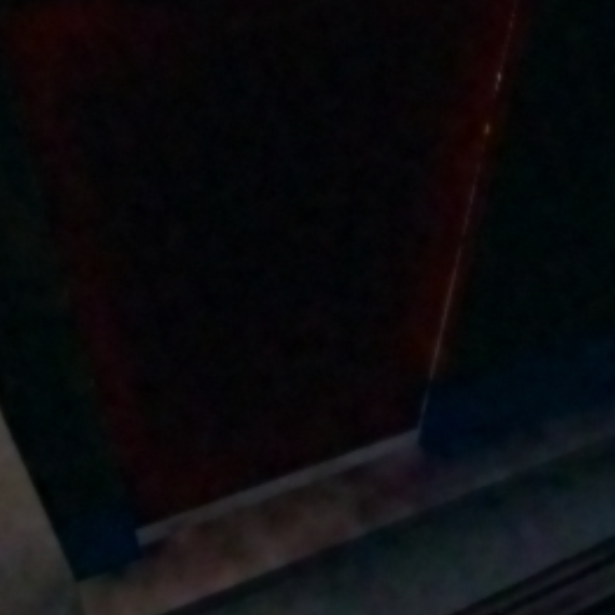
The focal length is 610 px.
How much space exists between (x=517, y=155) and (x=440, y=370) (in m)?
0.094

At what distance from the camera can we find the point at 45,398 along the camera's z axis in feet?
0.603

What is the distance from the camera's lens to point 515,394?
319 millimetres

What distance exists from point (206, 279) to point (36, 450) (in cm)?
8.3

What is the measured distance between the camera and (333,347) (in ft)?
0.847

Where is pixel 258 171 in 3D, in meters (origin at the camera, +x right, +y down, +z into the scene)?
(-0.017, -0.040, 0.199)

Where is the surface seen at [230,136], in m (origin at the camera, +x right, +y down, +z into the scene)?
(-0.025, -0.048, 0.188)

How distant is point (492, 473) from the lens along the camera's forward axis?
0.301m

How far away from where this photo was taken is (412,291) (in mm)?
263

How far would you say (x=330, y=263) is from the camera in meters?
0.234

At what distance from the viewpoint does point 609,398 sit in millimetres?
347

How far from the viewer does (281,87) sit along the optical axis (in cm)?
18.9

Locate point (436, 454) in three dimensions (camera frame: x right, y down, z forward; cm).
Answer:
(6.1, 7.6, 31.0)

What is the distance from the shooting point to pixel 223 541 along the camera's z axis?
0.854 feet
